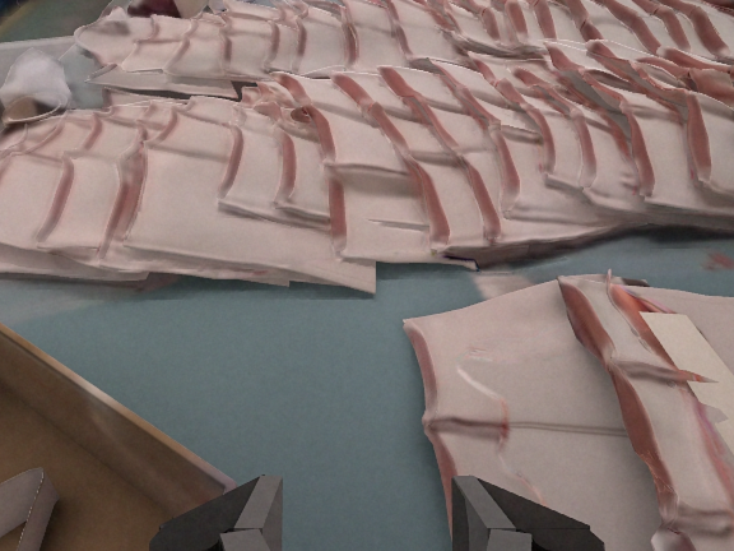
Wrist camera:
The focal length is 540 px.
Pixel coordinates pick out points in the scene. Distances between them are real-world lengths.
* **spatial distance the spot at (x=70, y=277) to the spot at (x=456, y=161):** 36cm
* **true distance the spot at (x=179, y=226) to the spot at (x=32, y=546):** 24cm
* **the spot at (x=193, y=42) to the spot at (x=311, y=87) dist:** 28cm
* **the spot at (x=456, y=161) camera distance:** 51cm
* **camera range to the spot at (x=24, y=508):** 30cm
